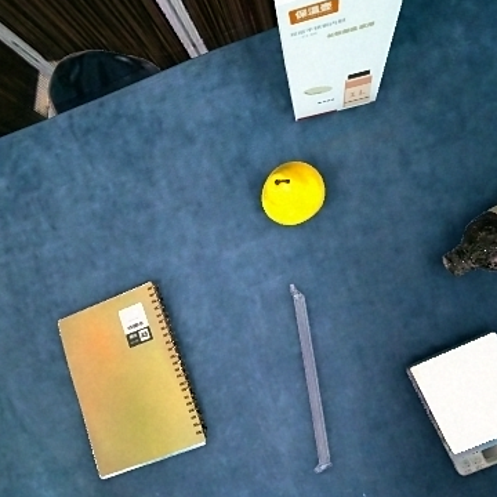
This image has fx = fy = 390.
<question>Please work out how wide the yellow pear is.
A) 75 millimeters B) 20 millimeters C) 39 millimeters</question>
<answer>A</answer>
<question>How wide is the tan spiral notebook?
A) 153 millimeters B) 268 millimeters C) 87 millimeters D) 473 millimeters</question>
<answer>A</answer>
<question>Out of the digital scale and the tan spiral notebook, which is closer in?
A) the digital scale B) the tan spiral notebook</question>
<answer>A</answer>
